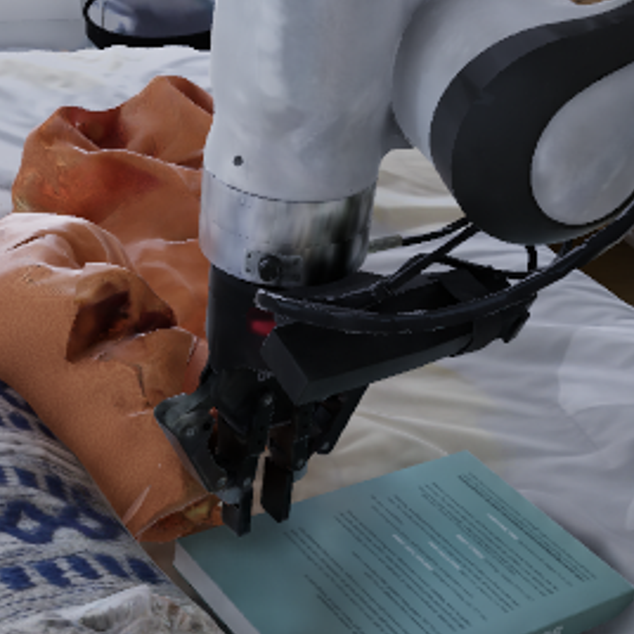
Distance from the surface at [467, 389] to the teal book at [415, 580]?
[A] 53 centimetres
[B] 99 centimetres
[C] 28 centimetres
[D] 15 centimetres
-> [C]
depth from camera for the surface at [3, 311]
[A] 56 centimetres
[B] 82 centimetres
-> [B]
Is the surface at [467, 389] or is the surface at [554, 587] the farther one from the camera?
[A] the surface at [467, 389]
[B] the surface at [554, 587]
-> [A]
